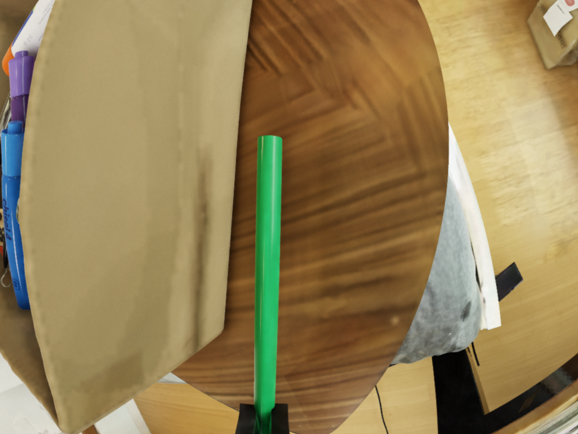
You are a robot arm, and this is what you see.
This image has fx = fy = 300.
Tell me: the green pencil at (269, 283) or the paper bag at (542, 27), which is nearer the camera? The green pencil
What's the range from the camera to the surface at (307, 233)? 0.14 m
Depth reading at the surface at (356, 103)? 0.13 m
what depth is the surface at (27, 45) at 0.10 m
I'm trying to figure out if the surface at (170, 359) or the surface at (142, 146) is closer to the camera. Which? The surface at (142, 146)
